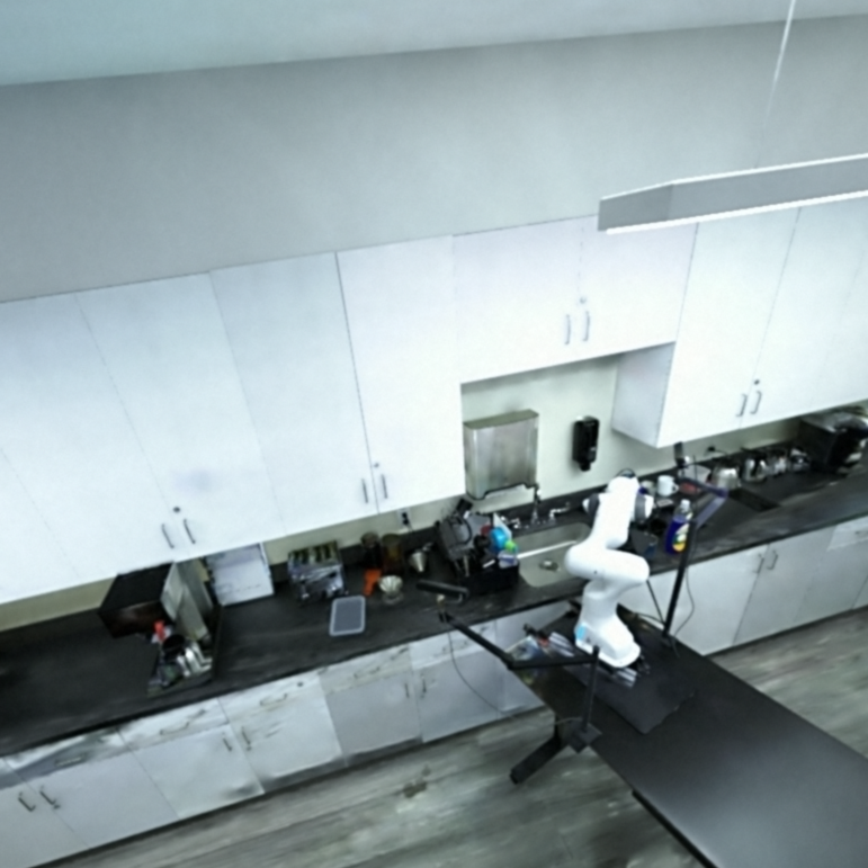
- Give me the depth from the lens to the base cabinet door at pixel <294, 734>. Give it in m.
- about 1.92 m
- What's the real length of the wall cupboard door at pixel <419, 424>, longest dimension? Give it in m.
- about 0.98 m
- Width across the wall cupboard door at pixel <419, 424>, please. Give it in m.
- about 0.40 m
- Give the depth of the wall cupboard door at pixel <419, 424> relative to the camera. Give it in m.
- about 1.70 m
